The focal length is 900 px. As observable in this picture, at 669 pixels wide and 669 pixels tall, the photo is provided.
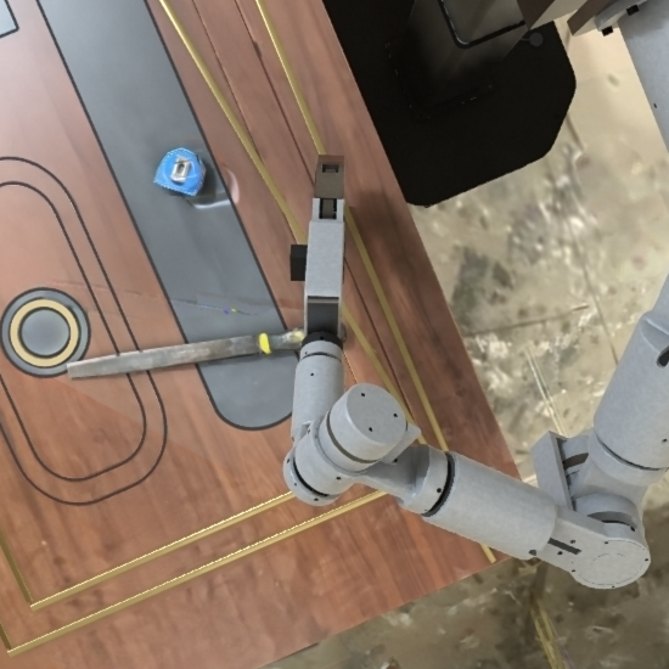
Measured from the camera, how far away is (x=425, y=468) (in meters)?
0.851

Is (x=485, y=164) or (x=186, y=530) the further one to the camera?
(x=485, y=164)

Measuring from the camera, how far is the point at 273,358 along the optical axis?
4.107ft

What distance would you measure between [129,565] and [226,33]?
0.748 m

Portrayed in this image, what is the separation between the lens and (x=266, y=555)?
1.271 meters

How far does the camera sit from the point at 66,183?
4.037 feet

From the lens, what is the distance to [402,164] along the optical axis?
188.4 cm

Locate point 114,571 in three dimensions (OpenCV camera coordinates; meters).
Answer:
(-0.307, 0.331, 1.268)

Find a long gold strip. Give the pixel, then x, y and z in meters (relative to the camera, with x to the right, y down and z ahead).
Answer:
(187, 40), at (-0.199, -0.400, 1.218)

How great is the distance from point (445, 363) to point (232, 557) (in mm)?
405

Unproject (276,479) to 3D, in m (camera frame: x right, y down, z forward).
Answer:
(-0.081, 0.204, 1.264)

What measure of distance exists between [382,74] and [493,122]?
0.253m

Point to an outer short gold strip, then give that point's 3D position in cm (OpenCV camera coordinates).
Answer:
(95, 617), at (-33.5, 39.6, 127.2)

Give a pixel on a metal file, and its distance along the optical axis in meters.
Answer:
(225, 346), 1.238 meters

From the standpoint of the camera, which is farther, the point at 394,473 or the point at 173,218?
the point at 173,218

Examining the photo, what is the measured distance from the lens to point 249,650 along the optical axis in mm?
1281

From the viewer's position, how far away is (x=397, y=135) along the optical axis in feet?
6.166

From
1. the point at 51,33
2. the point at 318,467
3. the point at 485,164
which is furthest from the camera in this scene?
the point at 485,164

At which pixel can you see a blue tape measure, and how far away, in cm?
[181,167], 119.7 cm

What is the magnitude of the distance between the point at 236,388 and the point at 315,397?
35.9 centimetres

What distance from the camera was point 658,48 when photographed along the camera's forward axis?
765 mm

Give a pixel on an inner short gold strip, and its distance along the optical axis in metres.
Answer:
(246,516), 1.265 metres
